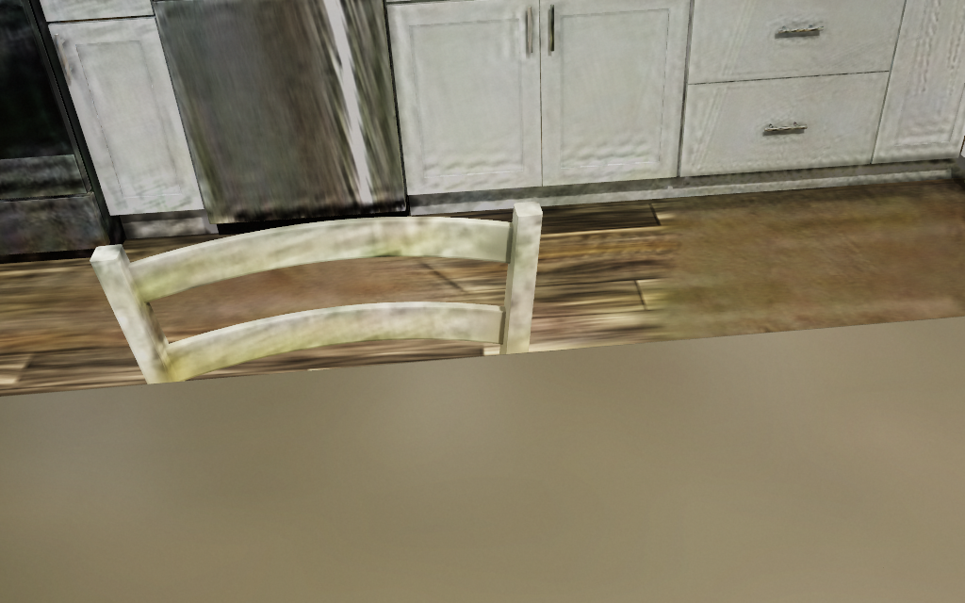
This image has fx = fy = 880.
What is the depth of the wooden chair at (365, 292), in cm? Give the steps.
Actual size ≈ 43.1 cm
Endpoints: (116, 316), (536, 276)
Apparent size = √((536 − 116)² + (316 − 276)²) = 422 px
Distance = focal length × actual size ÷ apparent size = 880 × 43.1 ÷ 422 = 89.9 cm
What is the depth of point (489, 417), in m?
0.696
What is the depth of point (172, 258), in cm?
90.0
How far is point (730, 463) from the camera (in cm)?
64.2
